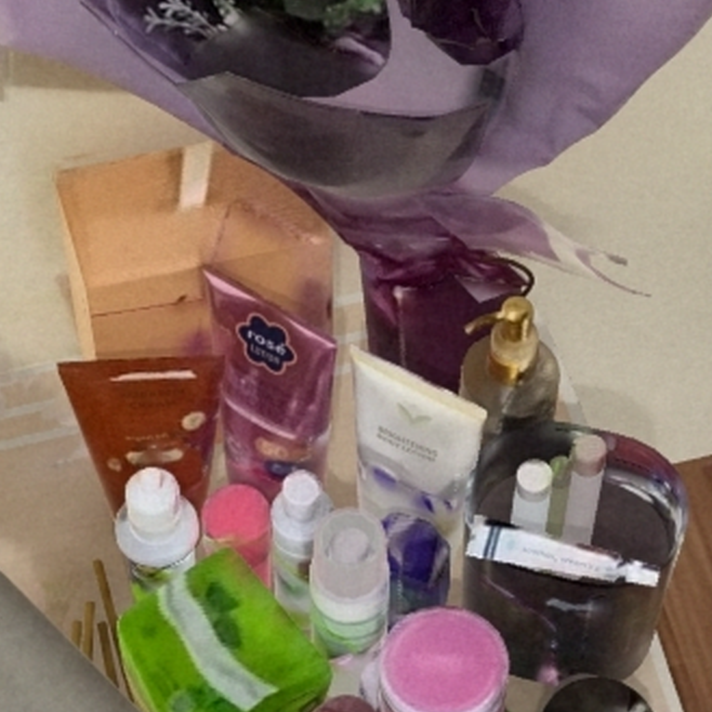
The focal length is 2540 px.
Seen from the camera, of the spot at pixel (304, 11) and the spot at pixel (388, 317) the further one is the spot at pixel (388, 317).
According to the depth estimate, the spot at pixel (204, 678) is 126 cm from the camera.
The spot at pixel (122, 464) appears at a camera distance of 132 cm.
